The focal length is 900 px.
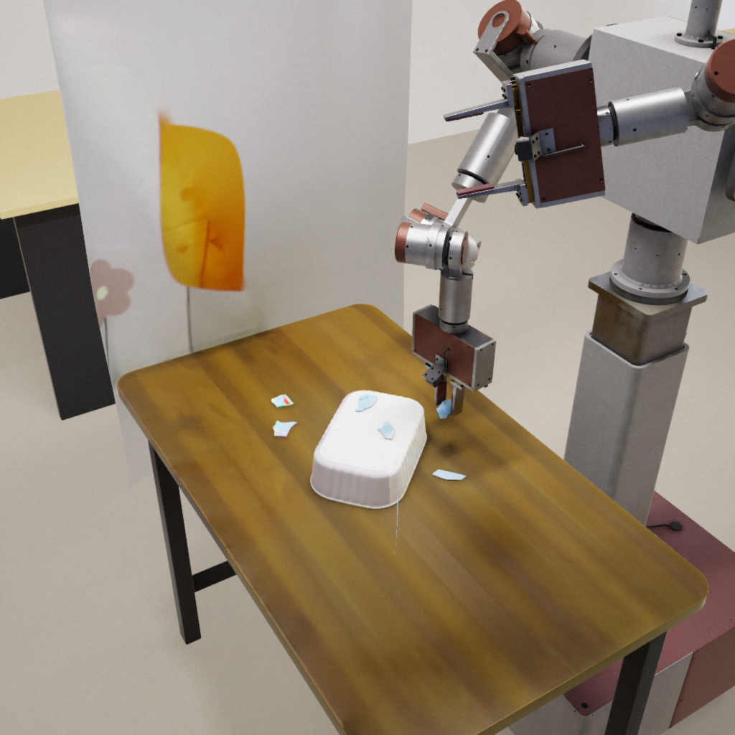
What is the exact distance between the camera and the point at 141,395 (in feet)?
5.727

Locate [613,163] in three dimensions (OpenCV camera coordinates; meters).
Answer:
(0.401, -0.333, 1.473)

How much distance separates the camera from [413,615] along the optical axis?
1.300m

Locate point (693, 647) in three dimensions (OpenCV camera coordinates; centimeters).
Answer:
(64.5, 55.4, 178.9)

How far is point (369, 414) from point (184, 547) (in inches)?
26.37

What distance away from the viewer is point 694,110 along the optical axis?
1023 millimetres

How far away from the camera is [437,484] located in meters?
1.535

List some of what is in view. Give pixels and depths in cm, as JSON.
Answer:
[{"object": "white storage bin", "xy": [367, 474], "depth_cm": 146.1}]

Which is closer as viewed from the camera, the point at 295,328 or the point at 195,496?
the point at 195,496

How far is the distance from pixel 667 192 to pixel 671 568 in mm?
578

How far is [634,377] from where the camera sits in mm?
1598

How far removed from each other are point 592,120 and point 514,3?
0.710 m

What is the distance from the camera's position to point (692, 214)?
136.5 centimetres

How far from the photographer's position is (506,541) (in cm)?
142.3

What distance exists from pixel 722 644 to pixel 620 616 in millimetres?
685

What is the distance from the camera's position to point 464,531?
144.2 centimetres

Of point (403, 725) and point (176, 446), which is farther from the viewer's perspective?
point (176, 446)

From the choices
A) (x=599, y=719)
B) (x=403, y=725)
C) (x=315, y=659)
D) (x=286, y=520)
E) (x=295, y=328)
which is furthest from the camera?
(x=295, y=328)
